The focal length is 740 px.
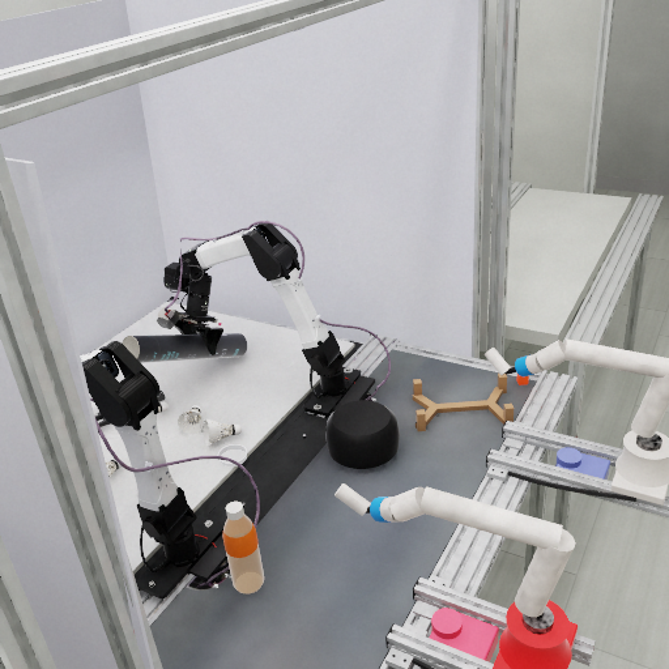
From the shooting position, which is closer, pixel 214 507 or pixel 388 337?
pixel 214 507

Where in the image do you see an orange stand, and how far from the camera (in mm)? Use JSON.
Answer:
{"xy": [478, 405], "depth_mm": 1809}

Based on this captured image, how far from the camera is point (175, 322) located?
1.877m

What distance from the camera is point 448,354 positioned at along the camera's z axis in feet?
6.698

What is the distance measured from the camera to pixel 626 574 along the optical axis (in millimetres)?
2291

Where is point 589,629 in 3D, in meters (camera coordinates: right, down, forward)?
(0.735, 0.848, 2.135)

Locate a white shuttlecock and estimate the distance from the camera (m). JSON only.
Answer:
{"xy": [190, 429], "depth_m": 1.836}

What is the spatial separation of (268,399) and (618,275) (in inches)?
48.00

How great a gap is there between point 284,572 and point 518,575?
115.7cm

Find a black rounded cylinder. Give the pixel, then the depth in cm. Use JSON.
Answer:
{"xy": [348, 434], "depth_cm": 163.1}

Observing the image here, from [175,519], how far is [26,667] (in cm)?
67.3

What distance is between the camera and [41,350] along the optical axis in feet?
2.398

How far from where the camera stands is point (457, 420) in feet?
5.871

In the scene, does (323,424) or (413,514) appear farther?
(323,424)

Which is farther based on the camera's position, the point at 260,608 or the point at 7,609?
the point at 260,608

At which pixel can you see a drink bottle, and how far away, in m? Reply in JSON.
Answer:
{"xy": [244, 531], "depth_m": 1.316}

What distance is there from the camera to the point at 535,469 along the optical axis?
61.92 inches

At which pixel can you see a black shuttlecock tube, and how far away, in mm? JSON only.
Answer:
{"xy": [197, 349], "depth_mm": 1936}

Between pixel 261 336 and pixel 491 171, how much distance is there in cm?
81.1

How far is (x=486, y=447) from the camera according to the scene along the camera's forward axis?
1694 mm

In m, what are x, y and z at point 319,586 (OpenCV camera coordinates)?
(-0.028, 0.472, 1.390)

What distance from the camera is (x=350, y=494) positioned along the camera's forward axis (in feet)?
3.989
